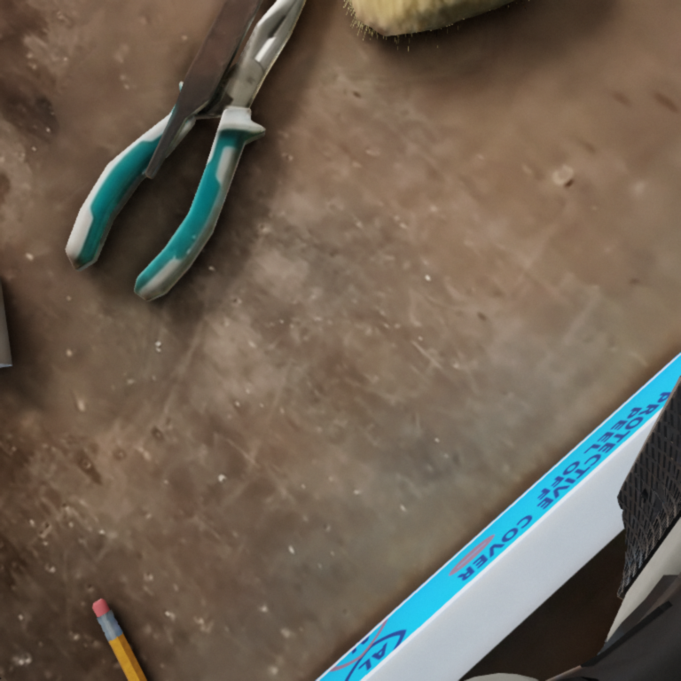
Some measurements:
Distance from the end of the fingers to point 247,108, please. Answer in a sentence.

Point 247,108 is 10.5 inches away.

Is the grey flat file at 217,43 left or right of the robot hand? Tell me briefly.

Easy: left.

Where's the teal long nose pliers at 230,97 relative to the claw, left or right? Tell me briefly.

The teal long nose pliers at 230,97? left.

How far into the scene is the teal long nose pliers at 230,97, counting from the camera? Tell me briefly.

14.9 inches, roughly.

